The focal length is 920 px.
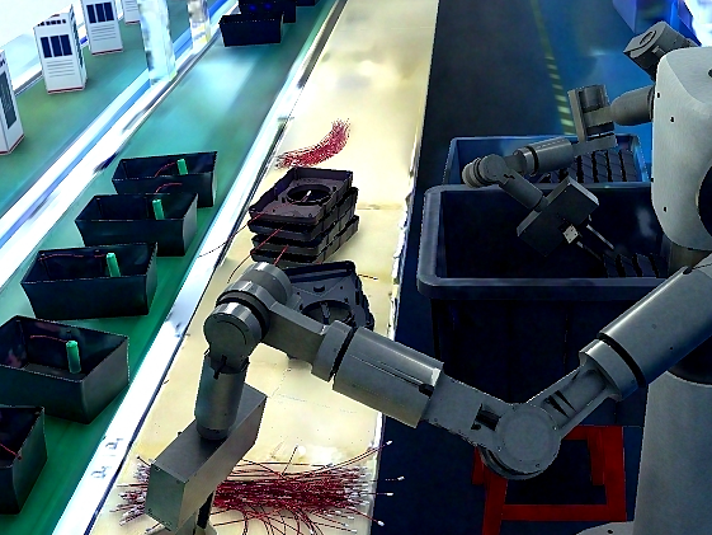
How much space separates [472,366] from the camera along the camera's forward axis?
2.03m

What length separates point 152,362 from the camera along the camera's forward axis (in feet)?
5.76

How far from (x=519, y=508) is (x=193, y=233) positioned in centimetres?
103.4

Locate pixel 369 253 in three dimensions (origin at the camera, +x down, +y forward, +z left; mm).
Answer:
(-32, 2104, -31)

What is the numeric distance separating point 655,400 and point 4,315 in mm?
1328

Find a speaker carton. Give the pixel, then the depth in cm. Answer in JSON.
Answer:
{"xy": [3, 132], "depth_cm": 282.7}

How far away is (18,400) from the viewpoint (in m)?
1.64

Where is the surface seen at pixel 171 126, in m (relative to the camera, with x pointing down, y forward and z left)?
(-0.465, 3.000, 0.607)

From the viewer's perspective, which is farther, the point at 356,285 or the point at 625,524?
the point at 625,524

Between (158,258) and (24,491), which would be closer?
(24,491)

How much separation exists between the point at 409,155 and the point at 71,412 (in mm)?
1339

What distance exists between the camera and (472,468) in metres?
2.61

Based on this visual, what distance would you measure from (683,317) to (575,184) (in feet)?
3.49

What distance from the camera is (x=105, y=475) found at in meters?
1.47

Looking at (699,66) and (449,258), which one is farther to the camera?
(449,258)

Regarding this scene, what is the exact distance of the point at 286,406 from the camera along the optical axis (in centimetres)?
161.3

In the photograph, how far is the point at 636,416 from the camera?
2056 mm

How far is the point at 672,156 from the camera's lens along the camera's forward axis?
134.4cm
